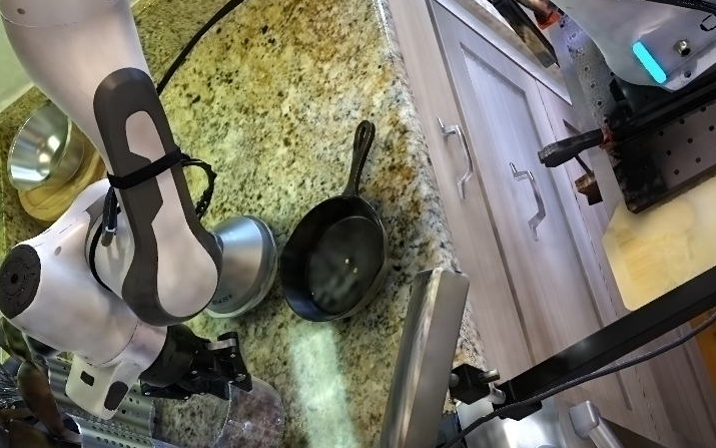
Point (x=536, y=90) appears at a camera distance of 2.1 m.
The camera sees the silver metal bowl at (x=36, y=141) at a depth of 1.9 m.
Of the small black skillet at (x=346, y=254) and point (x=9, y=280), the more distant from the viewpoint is the small black skillet at (x=346, y=254).
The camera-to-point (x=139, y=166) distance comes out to 1.1 m.
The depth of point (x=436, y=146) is 1.7 m.
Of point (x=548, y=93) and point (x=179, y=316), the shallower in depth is point (x=179, y=316).
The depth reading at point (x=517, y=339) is 1.6 m.
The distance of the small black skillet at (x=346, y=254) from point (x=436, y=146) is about 0.2 m.
